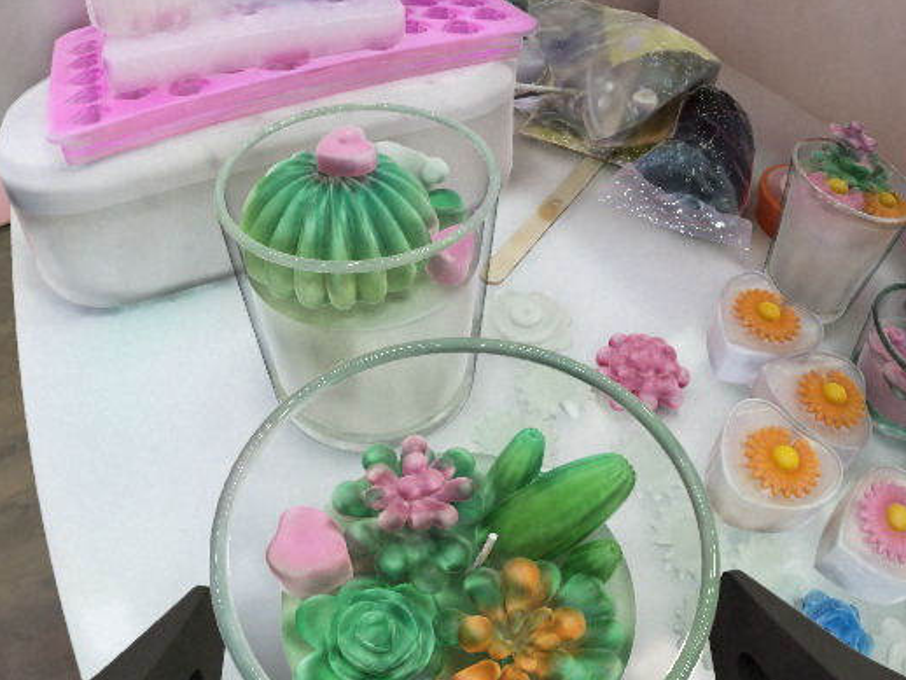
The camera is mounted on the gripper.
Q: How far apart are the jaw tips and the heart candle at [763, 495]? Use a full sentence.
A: From the fingertips, the distance to the heart candle at [763, 495] comes to 124mm.
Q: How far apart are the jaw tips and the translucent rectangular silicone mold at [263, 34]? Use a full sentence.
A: From the fingertips, the distance to the translucent rectangular silicone mold at [263, 34] comes to 205mm.
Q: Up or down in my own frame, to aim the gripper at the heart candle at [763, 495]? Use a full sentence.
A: To aim directly at the heart candle at [763, 495], the end effector must shift, in its own frame, down.
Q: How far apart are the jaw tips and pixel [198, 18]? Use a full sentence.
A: From the fingertips, the distance to pixel [198, 18] comes to 230mm.
